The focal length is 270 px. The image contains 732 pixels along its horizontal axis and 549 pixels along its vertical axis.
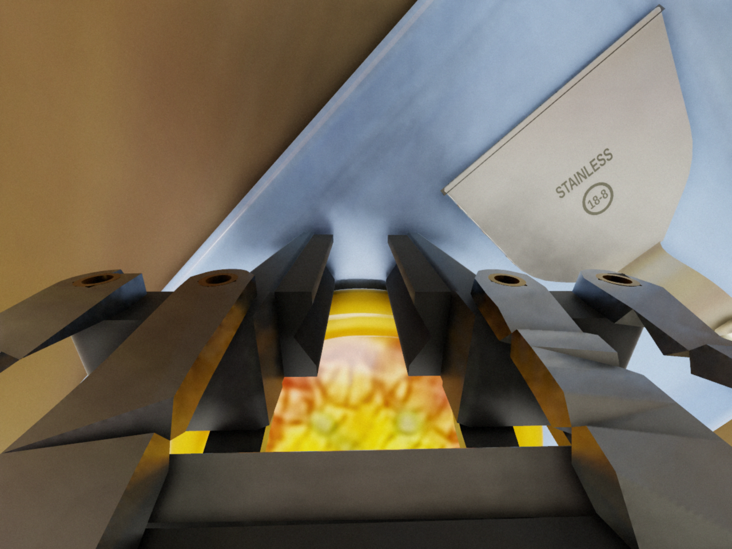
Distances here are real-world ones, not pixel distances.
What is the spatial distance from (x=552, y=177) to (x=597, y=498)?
0.12 meters

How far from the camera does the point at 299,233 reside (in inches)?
4.36

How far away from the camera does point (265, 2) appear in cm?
9.3

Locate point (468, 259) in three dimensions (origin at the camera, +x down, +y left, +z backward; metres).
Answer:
(-0.006, -0.044, -0.117)

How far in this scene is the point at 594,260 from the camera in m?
0.12

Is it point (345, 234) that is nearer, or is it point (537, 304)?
point (537, 304)

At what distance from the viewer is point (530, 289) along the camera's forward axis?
4.4cm

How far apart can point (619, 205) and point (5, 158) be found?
9.43 inches

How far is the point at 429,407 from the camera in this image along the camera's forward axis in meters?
0.12

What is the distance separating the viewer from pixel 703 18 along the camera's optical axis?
0.303 ft

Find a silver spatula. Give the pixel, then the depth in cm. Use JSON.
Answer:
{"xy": [530, 186], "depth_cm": 10.7}

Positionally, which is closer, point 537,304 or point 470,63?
point 537,304

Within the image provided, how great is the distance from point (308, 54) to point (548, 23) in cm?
8.5

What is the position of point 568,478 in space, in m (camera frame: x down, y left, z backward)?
(0.016, -0.016, -0.022)

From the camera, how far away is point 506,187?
0.349 ft

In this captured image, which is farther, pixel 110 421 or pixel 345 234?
pixel 345 234

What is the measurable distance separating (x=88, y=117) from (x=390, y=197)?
11.5 cm

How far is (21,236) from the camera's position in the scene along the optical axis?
11.0 centimetres
